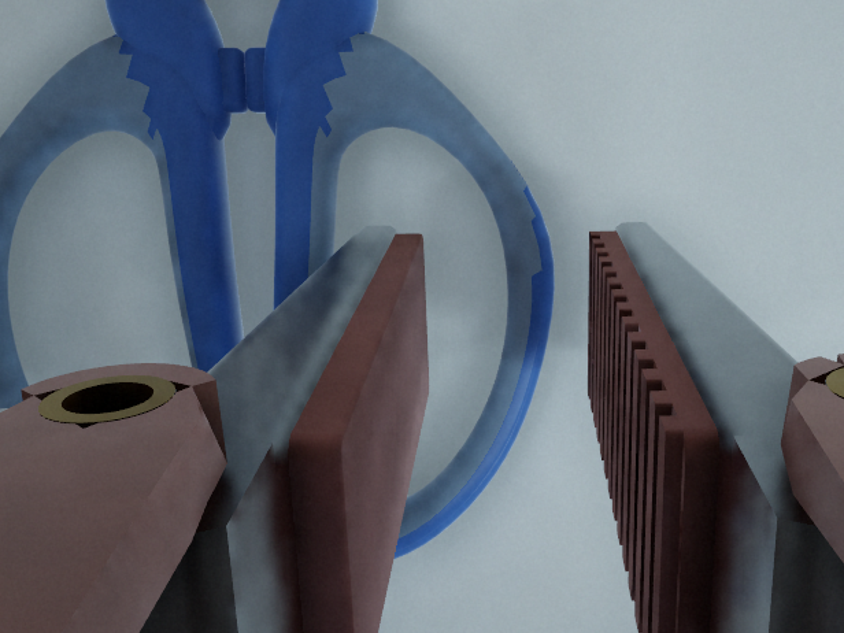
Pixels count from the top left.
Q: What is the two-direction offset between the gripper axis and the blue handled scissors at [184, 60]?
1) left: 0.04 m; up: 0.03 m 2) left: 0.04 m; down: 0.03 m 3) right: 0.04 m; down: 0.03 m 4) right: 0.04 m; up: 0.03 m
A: 1
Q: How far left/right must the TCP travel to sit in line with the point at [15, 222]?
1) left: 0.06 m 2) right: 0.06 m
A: 1
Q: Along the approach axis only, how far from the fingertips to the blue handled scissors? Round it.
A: 0.01 m
